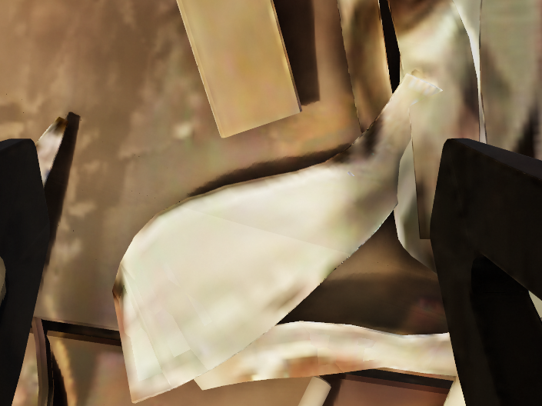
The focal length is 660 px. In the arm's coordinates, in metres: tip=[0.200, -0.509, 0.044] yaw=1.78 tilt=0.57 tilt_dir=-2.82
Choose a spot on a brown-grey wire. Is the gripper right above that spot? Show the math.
Brown-grey wire: at (41, 335)
Spot straight below the gripper: (263, 178)
Offset right in the image ~ -0.054 m
Offset up in the image ~ -0.039 m
Image right, in the arm's axes = (cos(yaw), sin(yaw)) = (cos(1.78), sin(1.78)) = (-0.208, 0.978)
Image up, in the arm's axes = (-sin(yaw), cos(yaw)) = (-0.978, -0.208)
Move = offset right * image right + offset up * image up = -0.054 * (-0.208, 0.978) + (-0.039) * (-0.978, -0.208) = (0.049, -0.045) m
Target = tip + move = (0.200, -0.509) + (0.049, -0.045) = (0.249, -0.554) m
Length of the move = sqrt(0.049**2 + (-0.045)**2) = 0.067 m
Lined up (within 0.02 m)? 0.067 >= 0.02, so no
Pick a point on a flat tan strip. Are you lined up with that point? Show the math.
Flat tan strip: at (255, 80)
Spot straight below the gripper: (263, 178)
Offset right in the image ~ -0.002 m
Offset up in the image ~ 0.022 m
Image right, in the arm's axes = (cos(yaw), sin(yaw)) = (cos(1.78), sin(1.78)) = (-0.208, 0.978)
Image up, in the arm's axes = (-sin(yaw), cos(yaw)) = (-0.978, -0.208)
Move = offset right * image right + offset up * image up = -0.002 * (-0.208, 0.978) + 0.022 * (-0.978, -0.208) = (-0.021, -0.007) m
Target = tip + move = (0.200, -0.509) + (-0.021, -0.007) = (0.179, -0.516) m
Length of the move = sqrt((-0.021)**2 + (-0.007)**2) = 0.022 m
Lined up (within 0.02 m)? 0.022 >= 0.02, so no
